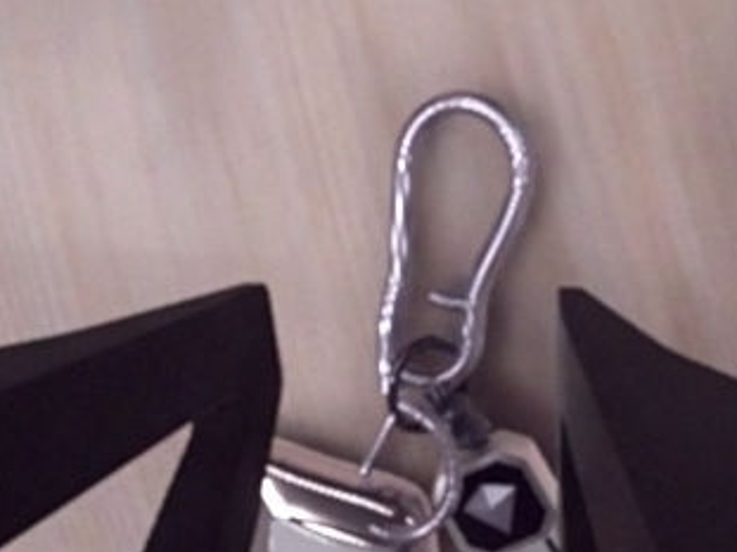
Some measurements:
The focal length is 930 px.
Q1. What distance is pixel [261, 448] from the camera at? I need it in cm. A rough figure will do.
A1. Maybe 10 centimetres.

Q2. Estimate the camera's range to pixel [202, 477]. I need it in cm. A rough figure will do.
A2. I'd estimate 9 centimetres.

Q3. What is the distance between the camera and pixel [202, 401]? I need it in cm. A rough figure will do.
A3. I'd estimate 8 centimetres.

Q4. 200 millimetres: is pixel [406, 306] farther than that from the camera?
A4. no

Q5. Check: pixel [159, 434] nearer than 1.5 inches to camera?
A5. no

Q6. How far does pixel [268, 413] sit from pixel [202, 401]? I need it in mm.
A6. Around 20 millimetres, point to point.

